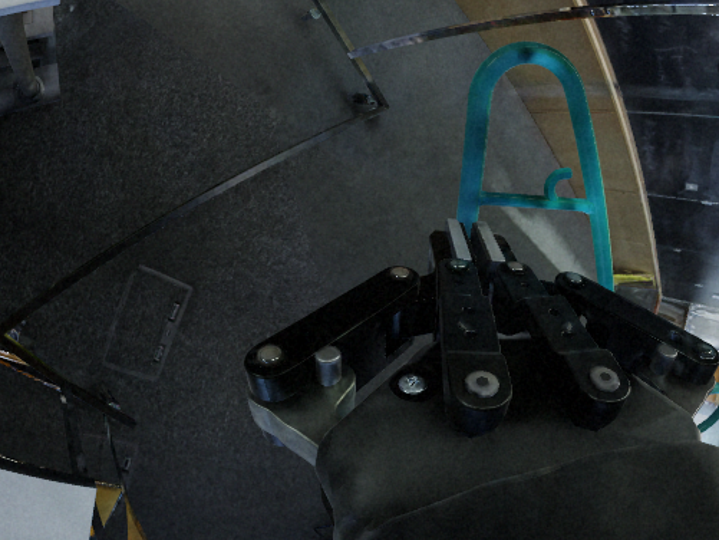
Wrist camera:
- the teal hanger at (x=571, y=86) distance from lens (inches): 4.8
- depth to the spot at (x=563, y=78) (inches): 4.8
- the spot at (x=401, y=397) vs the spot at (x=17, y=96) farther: spot at (x=17, y=96)
